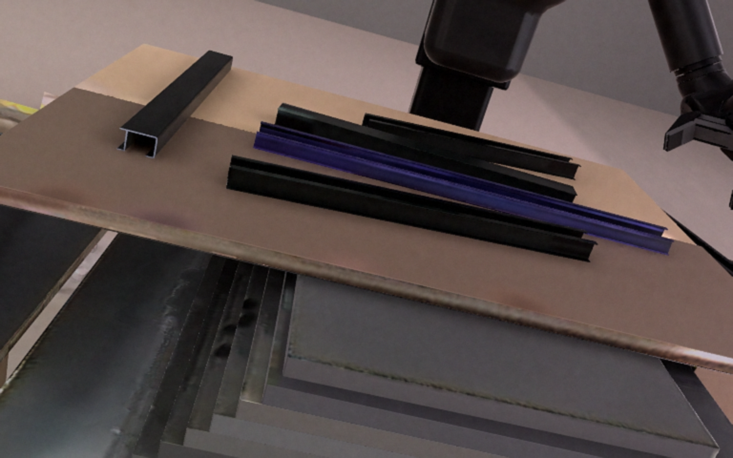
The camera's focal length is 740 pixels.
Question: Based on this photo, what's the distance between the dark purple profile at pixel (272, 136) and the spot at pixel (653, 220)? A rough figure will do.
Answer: A straight line from the dark purple profile at pixel (272, 136) to the spot at pixel (653, 220) would be 0.54 meters long.

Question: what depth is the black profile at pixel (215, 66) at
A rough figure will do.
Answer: The range from the camera to the black profile at pixel (215, 66) is 1.06 meters.

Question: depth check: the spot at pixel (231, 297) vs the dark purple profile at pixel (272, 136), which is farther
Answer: Comparing the dark purple profile at pixel (272, 136) and the spot at pixel (231, 297), the more distant object is the dark purple profile at pixel (272, 136).

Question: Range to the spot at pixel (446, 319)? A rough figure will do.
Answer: Looking through the camera, the spot at pixel (446, 319) is about 0.65 meters away.

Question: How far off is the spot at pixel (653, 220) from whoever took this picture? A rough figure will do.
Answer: The estimated depth of the spot at pixel (653, 220) from the camera is 1.03 meters.

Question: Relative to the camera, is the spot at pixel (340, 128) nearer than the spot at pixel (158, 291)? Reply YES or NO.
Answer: NO.

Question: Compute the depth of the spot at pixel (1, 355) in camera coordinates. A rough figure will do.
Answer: The distance from the camera to the spot at pixel (1, 355) is 0.73 meters.

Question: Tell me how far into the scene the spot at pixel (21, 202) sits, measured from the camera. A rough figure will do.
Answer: The camera is separated from the spot at pixel (21, 202) by 0.62 meters.

